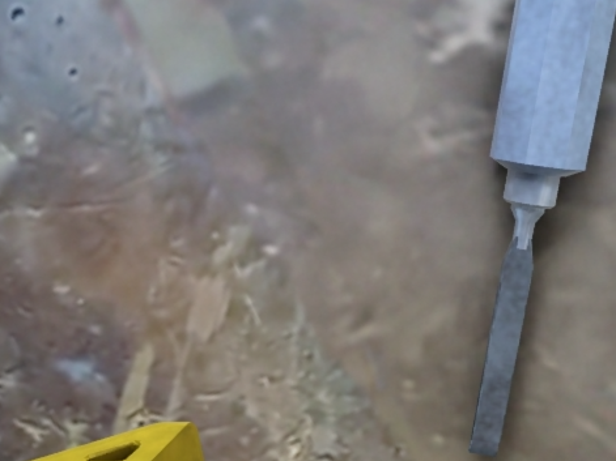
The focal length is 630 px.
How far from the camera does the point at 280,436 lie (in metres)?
0.255

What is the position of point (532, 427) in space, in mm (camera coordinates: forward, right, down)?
(237, 86, 75)

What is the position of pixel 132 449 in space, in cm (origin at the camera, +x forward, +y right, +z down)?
(8.7, -2.3, 2.9)

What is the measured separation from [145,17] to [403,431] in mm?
184

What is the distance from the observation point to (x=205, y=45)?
232 mm

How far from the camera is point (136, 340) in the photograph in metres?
0.258

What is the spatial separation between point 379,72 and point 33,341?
17.6 cm

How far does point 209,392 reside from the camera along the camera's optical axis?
0.842ft

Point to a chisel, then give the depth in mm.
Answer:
(539, 84), 187 mm

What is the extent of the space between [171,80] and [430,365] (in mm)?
145

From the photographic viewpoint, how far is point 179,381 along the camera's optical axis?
258 mm

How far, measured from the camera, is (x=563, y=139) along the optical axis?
188 millimetres

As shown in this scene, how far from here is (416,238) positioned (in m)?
0.232

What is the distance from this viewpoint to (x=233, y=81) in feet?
0.763

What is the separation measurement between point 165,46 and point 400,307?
0.130 meters
